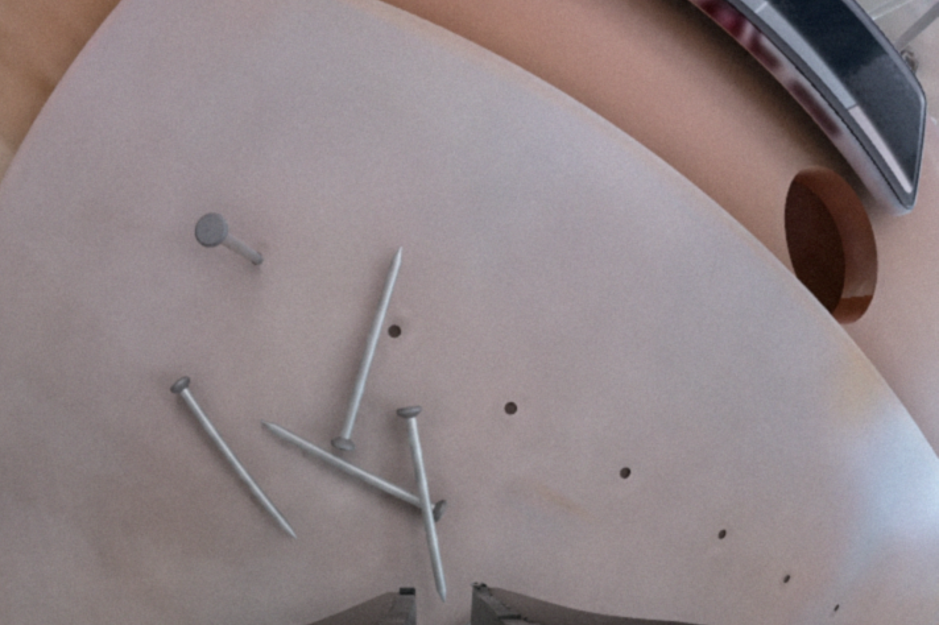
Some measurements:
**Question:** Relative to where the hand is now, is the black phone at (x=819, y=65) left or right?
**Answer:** right

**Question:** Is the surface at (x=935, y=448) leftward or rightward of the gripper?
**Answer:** right

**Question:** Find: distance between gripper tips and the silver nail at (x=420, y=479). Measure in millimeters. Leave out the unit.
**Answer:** 26

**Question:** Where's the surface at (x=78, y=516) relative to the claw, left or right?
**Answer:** left

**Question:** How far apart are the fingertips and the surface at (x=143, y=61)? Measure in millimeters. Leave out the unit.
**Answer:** 137

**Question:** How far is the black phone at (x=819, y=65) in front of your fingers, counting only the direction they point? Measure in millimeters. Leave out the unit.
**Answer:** 16

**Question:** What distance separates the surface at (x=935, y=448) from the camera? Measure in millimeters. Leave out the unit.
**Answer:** 107

